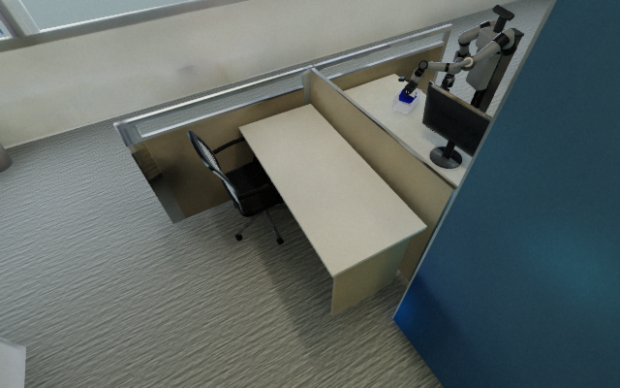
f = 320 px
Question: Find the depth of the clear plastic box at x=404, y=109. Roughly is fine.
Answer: 8ft

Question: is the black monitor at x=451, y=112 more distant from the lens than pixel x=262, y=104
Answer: nope

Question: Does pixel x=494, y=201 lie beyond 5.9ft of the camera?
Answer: nope

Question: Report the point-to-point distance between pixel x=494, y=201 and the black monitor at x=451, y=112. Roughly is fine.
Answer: 3ft

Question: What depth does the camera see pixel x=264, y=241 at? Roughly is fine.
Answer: 8ft

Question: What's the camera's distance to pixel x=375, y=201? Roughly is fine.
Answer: 6ft

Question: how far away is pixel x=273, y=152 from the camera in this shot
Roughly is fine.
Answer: 7ft

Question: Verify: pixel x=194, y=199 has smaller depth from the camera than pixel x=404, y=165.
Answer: nope

